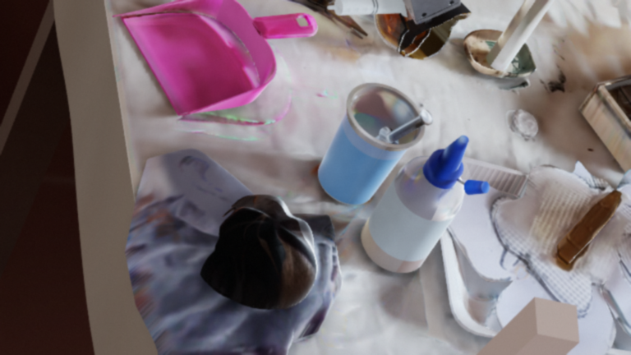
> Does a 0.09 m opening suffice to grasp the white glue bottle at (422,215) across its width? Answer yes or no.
yes
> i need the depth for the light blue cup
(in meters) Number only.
1.64
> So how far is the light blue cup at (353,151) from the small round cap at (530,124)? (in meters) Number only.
0.28
